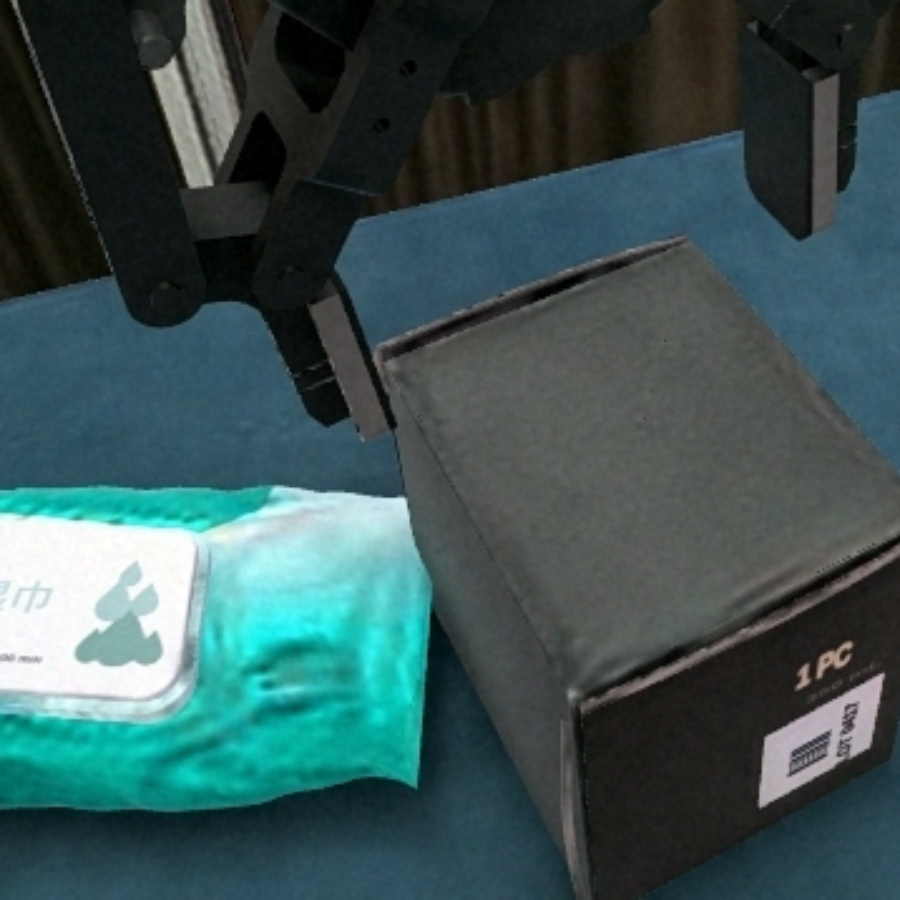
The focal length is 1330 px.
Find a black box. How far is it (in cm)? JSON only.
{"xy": [677, 519], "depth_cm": 27.7}
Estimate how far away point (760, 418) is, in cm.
29.4
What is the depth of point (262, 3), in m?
0.788
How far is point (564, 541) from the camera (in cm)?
27.5
